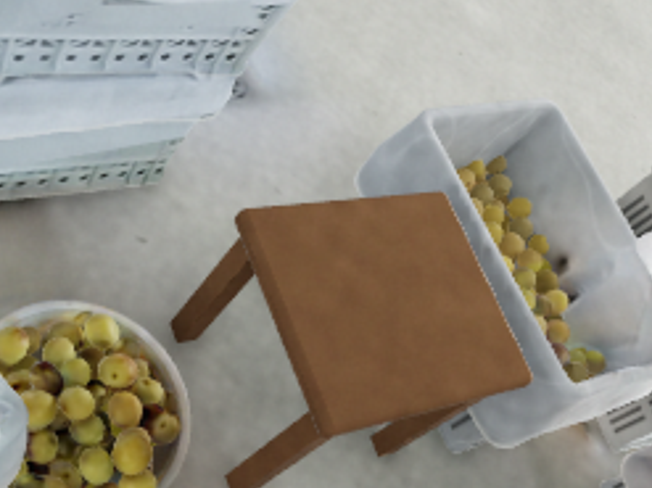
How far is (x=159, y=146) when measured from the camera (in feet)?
3.976

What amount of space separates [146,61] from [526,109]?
58.9 centimetres

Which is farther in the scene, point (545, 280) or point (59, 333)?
point (545, 280)

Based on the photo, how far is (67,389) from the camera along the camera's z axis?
36.75 inches

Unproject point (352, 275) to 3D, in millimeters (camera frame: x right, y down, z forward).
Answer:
(28, 35, 1019)

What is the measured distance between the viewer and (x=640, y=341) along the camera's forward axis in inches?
52.70

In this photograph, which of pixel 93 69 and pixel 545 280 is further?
pixel 545 280

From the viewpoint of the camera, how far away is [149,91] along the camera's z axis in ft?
3.501

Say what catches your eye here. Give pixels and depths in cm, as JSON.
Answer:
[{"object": "low stool", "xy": [436, 333], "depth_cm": 103.7}]

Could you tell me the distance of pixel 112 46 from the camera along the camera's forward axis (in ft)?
3.214

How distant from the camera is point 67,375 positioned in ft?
3.108

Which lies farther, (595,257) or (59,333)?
(595,257)

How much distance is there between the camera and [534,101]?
1393mm

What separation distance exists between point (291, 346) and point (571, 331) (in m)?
0.627

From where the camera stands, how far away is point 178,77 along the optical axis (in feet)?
3.526

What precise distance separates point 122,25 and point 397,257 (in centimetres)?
38.5

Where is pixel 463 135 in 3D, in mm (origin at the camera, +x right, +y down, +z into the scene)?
(190, -148, 1349)

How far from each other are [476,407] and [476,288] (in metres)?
0.197
